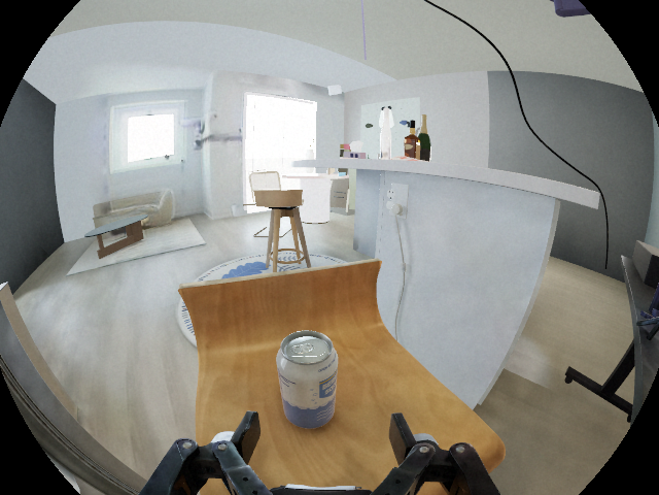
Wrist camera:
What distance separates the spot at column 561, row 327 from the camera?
1.104 m

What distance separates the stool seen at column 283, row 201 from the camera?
1.668 m

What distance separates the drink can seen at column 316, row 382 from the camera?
0.210 m

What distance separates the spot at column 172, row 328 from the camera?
1.201 m

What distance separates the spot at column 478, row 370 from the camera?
0.612 m

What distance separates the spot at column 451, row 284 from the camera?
0.669 m

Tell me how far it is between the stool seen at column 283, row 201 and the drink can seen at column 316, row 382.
1.559 m

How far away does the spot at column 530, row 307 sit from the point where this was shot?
0.514 m

